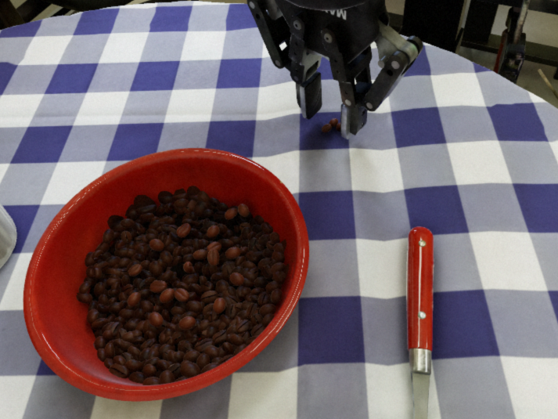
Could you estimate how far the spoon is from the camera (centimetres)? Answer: 29.6 cm
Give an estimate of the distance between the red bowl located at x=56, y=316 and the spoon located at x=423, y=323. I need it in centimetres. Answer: 21.5 cm
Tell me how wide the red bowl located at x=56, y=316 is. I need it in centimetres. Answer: 16.0 cm
